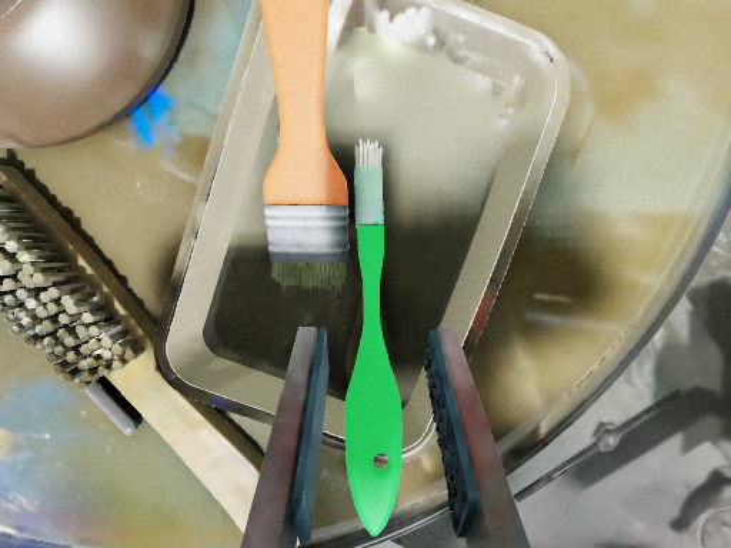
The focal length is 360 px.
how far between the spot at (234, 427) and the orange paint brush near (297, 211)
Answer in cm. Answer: 11.8 cm
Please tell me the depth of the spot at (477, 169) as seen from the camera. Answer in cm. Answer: 15.7 cm
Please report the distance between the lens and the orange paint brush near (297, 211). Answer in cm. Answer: 14.9 cm
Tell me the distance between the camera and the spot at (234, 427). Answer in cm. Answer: 18.6 cm
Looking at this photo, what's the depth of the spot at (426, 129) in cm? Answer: 15.5 cm
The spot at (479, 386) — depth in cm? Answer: 18.4 cm
